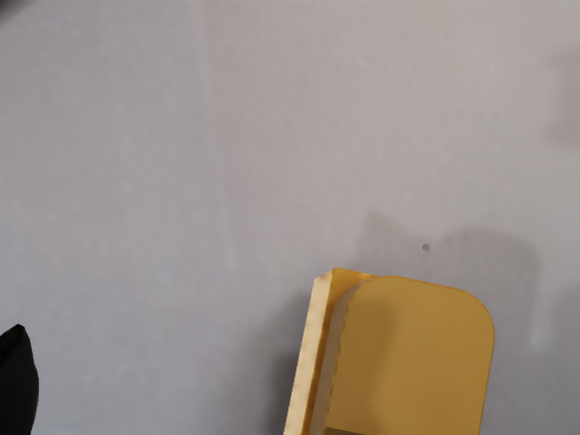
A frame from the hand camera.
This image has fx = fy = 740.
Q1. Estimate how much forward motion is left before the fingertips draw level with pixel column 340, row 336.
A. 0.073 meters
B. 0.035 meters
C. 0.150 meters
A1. B.

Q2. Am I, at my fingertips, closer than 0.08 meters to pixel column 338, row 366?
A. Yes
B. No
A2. A.

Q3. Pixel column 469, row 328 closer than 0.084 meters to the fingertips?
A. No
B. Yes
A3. B.

